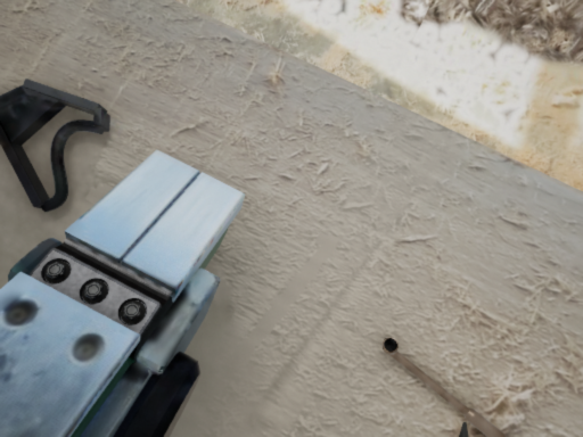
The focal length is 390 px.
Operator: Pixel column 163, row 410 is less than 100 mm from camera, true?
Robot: no
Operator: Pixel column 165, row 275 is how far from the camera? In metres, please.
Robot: 0.225 m
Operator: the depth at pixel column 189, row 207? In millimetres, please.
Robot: 261 mm
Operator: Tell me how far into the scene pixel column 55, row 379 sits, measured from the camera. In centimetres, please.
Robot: 17.8 cm
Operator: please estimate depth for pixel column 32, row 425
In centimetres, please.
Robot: 16.5 cm
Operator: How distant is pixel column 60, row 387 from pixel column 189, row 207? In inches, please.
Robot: 4.9 in
